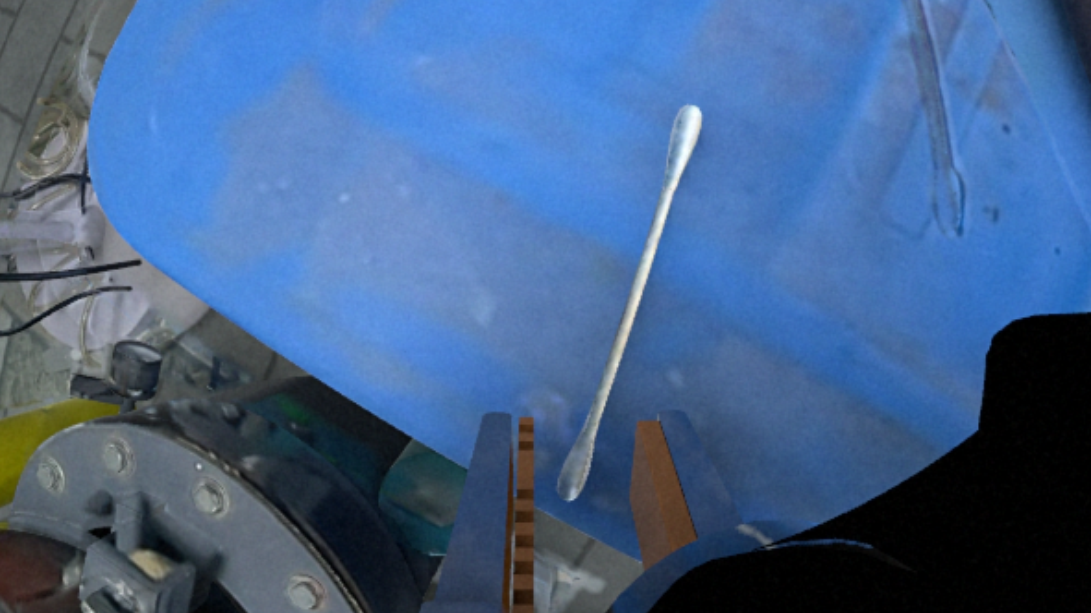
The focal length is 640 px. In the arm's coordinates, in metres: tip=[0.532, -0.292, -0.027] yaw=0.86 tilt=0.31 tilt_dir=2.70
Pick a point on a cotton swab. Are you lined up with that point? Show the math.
Cotton swab: pixel (674, 167)
Spot straight below the gripper: (584, 431)
Gap right in the picture: about 0.014 m
Gap up in the picture: about 0.044 m
Picture right, in the arm's axes = (cos(yaw), sin(yaw)) = (cos(0.86), sin(0.86)) = (0.652, 0.758)
Picture up, in the arm's axes = (-sin(yaw), cos(yaw)) = (-0.758, 0.652)
Move = gap right * picture right + gap up * picture up = 0.014 * (0.652, 0.758) + 0.044 * (-0.758, 0.652) = (-0.024, 0.039) m
Target = tip + move = (0.532, -0.292) + (-0.024, 0.039) = (0.508, -0.253) m
Length of the move = sqrt((-0.024)^2 + 0.039^2) = 0.046 m
Lined up (within 0.02 m)? 0.046 >= 0.02, so no
